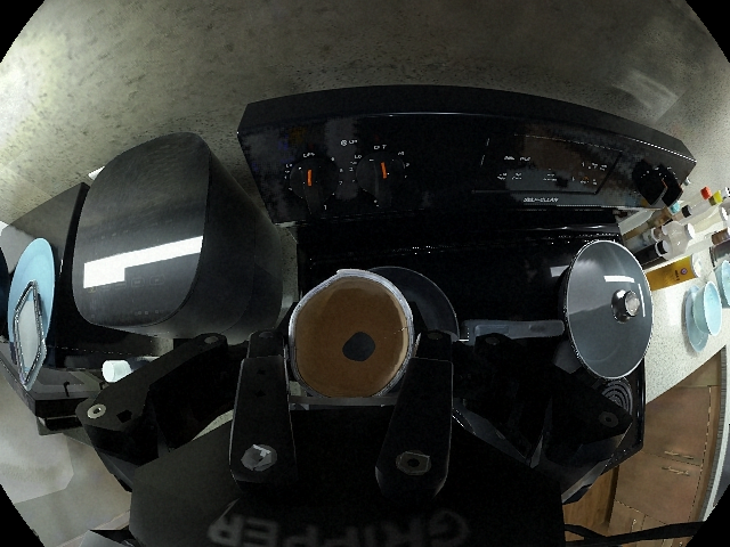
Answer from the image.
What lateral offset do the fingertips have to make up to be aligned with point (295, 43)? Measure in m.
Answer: Left by 0.071 m.
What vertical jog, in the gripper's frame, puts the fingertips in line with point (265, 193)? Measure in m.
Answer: Up by 0.070 m.
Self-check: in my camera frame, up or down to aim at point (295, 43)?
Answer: Up.
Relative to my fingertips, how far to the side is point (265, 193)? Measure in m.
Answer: Left by 0.111 m.
